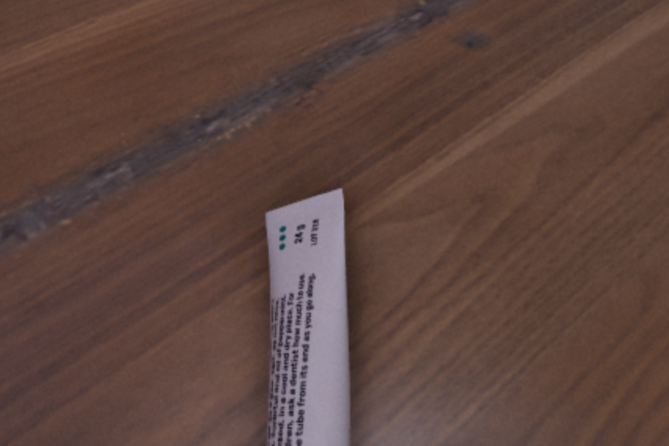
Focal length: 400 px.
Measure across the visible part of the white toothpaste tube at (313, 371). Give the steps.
Actual size ≈ 2.6 cm
Edges: (270, 371), (350, 371)
Apparent size = 350 - 270 = 80 px
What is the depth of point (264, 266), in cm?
15.6
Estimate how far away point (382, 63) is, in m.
0.207
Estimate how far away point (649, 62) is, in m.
0.213
